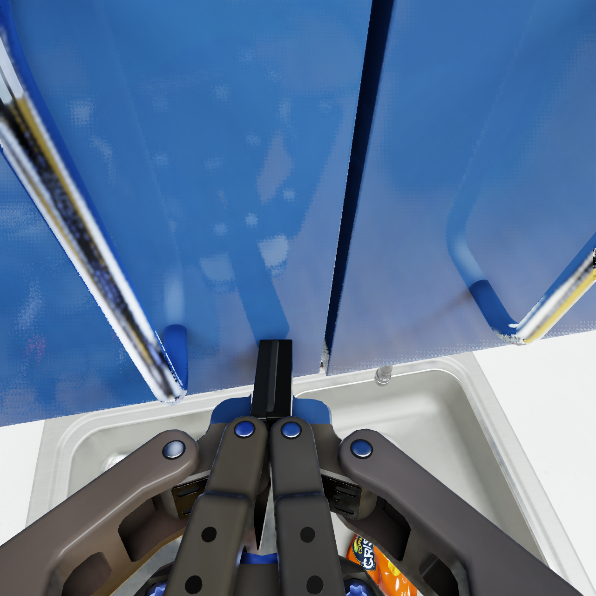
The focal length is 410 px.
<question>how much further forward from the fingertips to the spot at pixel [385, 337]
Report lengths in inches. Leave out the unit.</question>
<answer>0.5</answer>
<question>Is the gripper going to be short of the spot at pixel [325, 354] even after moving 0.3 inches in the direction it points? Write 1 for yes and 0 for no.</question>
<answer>1</answer>
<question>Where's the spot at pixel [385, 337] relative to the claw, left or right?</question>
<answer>right</answer>
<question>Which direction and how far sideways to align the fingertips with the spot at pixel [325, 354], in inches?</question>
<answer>right by 0.8</answer>
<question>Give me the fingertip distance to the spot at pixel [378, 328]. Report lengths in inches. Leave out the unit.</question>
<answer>1.6</answer>
